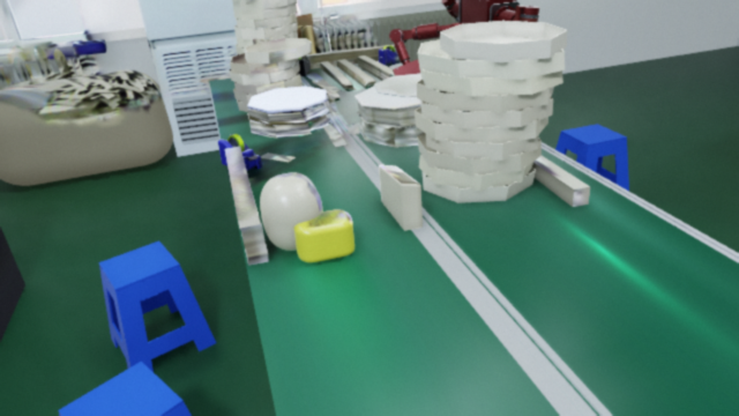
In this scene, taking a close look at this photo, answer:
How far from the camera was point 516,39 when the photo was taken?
177.0 centimetres

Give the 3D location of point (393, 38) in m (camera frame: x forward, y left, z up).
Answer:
(2.547, -0.110, 0.788)

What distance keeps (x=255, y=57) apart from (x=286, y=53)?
152 mm

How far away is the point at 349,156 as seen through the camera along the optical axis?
2136 mm

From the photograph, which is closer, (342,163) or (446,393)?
(446,393)

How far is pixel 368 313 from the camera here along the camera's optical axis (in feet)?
4.165

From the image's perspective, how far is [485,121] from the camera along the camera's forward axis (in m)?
1.613

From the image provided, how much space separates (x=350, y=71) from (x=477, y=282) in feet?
7.136

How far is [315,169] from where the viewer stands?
2.048 metres

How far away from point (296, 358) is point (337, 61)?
2636 millimetres

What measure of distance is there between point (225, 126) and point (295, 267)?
132.7 centimetres

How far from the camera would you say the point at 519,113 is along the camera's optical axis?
1591 millimetres

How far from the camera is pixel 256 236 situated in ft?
4.781

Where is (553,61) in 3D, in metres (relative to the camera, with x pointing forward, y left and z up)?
(1.573, -0.530, 0.420)

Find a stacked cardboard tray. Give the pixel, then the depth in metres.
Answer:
(485,197), 1.713 metres

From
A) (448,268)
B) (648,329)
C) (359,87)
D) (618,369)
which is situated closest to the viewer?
(618,369)

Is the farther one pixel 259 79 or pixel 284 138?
pixel 259 79

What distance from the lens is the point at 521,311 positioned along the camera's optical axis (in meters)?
1.239
